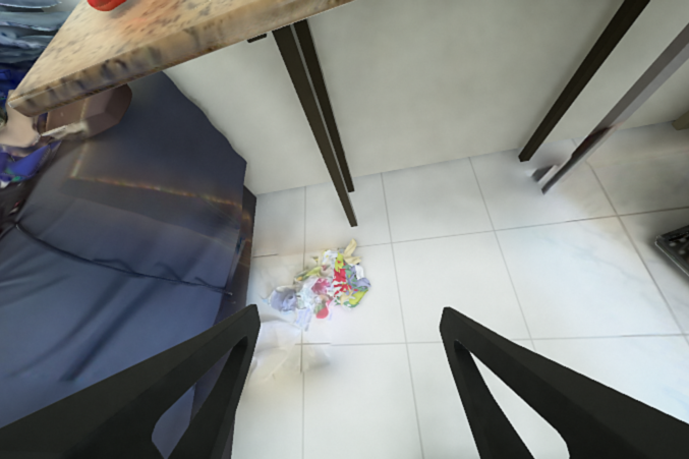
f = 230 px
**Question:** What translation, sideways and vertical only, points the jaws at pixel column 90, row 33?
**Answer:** left 292 mm, up 182 mm

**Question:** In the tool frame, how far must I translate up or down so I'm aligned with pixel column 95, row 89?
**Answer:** up 121 mm

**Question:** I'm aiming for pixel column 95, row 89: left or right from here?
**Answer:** left

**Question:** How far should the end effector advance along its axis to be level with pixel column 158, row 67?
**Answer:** about 176 mm

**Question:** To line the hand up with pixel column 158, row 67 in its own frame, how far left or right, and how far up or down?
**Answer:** left 183 mm, up 137 mm

